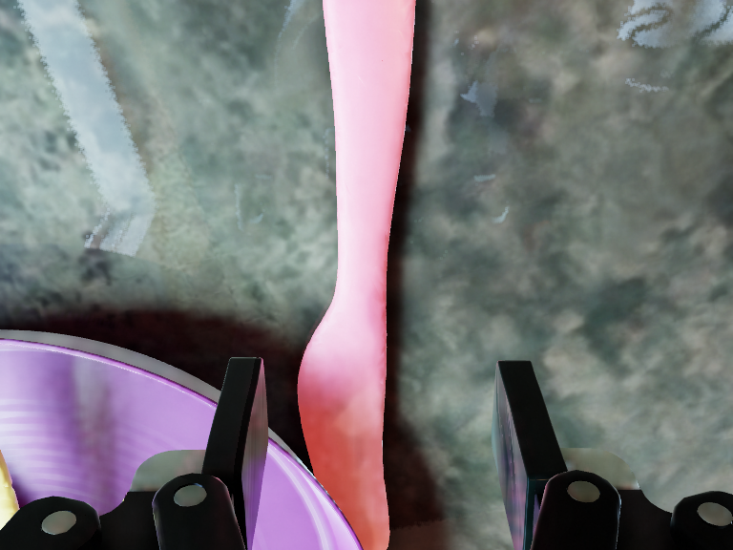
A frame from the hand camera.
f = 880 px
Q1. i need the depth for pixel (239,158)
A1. Looks like 19.7 cm.

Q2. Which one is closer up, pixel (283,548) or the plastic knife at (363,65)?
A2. The plastic knife at (363,65).

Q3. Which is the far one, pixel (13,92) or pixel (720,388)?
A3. That would be pixel (720,388).

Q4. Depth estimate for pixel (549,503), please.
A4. That's 13.6 cm.

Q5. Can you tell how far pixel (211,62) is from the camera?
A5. Maybe 18.7 cm.

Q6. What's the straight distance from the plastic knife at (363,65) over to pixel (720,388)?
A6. Roughly 12.5 cm.

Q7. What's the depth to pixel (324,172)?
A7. I'd estimate 19.9 cm.

